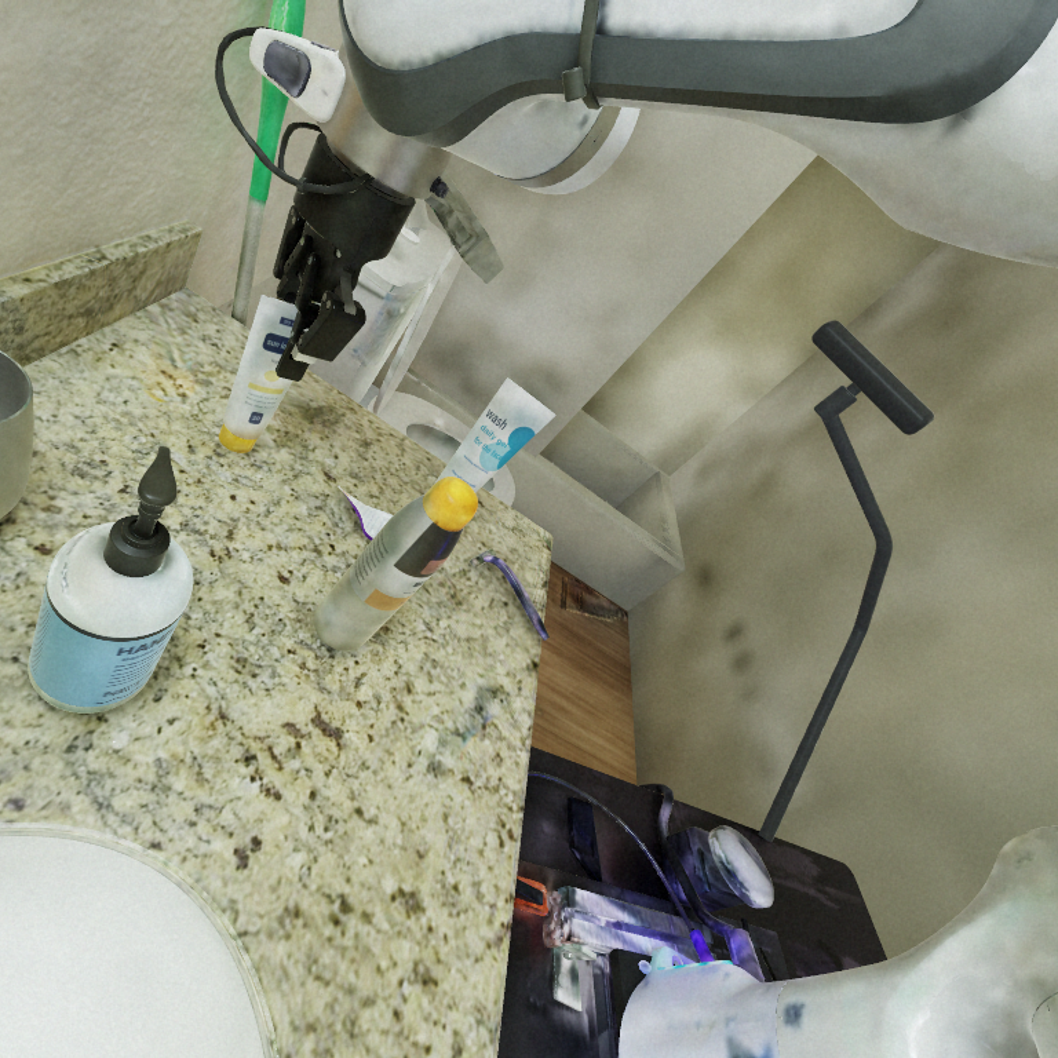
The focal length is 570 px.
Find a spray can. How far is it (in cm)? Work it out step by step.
Pixel: (390, 586)
Edge pixels: (360, 553), (407, 599)
Apparent span = √((407 - 360)² + (599 - 553)²) = 66 px
Physical span ≈ 5.1 cm
Distance from the camera = focal length · physical span / apparent span = 570 · 5.1 / 66 = 44.0 cm
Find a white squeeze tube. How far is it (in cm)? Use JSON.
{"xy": [507, 427], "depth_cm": 57.4}
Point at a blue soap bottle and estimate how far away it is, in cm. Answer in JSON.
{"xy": [108, 633], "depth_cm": 28.7}
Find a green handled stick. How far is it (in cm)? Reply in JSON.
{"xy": [252, 240], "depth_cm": 62.8}
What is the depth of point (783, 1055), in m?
0.39
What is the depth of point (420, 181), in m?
0.38
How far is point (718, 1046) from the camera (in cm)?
42.4
